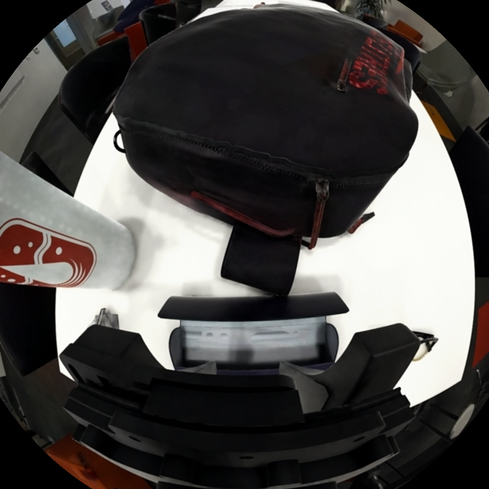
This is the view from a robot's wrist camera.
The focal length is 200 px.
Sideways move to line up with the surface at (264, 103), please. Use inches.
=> Roughly 0.4 inches to the right.
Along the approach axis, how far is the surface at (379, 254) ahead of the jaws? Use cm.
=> Estimated 9.9 centimetres.
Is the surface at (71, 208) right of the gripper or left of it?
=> I'd say left.
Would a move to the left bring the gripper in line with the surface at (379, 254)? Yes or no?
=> no
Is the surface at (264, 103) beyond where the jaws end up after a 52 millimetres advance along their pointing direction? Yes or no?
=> no
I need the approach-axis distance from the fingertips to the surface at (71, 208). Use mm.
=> About 16 millimetres.
